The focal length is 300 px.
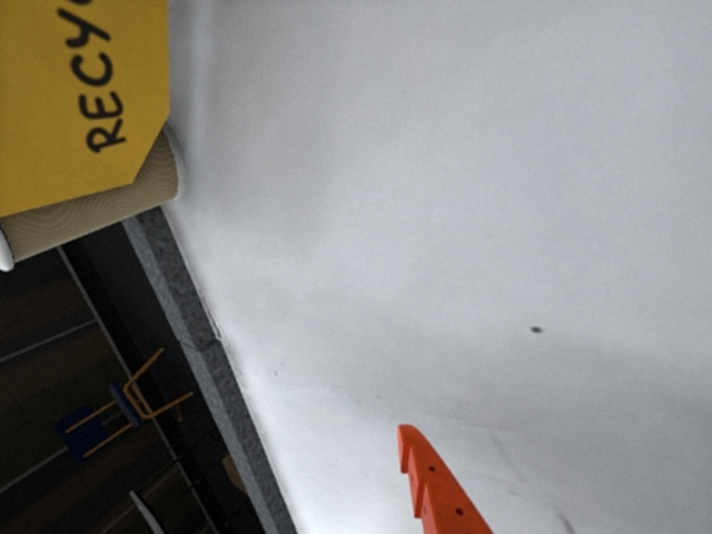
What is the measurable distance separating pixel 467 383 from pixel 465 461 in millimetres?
48

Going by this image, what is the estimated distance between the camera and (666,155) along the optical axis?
0.228 feet

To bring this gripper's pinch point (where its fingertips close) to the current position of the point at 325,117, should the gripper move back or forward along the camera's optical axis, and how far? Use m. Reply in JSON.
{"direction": "forward", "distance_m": 0.026}

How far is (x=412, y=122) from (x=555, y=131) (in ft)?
0.134

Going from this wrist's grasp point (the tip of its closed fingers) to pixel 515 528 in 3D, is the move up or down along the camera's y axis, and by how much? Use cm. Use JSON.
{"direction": "down", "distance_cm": 7.5}

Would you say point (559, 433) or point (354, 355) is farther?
point (354, 355)

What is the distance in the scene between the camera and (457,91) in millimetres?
88

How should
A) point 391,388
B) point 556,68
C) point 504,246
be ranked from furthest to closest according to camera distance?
1. point 391,388
2. point 504,246
3. point 556,68

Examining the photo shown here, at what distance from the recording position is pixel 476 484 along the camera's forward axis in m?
0.145

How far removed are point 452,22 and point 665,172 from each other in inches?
2.57

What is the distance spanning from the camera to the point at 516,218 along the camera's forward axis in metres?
0.092

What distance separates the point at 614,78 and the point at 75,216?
8.06 inches

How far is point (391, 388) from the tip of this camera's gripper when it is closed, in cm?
6.9

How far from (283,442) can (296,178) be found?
0.229 meters

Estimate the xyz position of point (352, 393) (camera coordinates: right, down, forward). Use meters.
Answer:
(-0.002, 0.073, 0.175)

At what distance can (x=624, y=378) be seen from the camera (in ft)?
0.301

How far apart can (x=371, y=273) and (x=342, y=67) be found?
7.8 cm

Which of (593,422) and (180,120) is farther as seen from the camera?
(180,120)

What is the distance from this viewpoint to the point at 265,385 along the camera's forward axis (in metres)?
0.236

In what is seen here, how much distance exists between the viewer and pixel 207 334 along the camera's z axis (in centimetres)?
24.7

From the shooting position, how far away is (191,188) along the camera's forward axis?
0.188 meters

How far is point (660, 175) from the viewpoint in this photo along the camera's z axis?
0.071 meters

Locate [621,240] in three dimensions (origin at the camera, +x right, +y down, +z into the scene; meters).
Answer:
(0.070, -0.007, 0.080)

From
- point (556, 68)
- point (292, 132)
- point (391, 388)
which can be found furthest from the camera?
point (391, 388)

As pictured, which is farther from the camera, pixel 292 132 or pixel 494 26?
pixel 292 132

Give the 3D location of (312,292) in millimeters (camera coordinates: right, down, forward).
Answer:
(-23, 13, 160)

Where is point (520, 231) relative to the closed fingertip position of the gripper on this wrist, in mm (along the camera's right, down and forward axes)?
(54, -58, 2)
